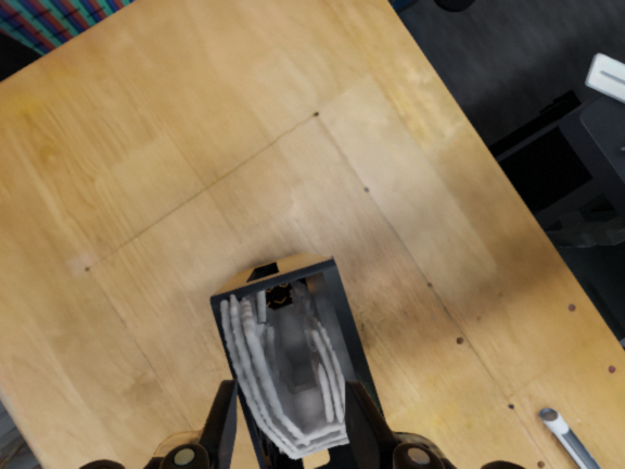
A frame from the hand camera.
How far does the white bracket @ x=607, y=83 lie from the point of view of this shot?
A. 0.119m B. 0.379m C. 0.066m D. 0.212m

B

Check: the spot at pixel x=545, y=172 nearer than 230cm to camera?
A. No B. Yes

B

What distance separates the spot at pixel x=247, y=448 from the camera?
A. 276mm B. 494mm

A

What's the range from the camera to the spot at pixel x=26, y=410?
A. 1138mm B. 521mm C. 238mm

C

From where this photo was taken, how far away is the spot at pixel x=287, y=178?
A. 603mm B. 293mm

B

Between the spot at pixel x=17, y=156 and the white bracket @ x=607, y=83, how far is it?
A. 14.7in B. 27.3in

B

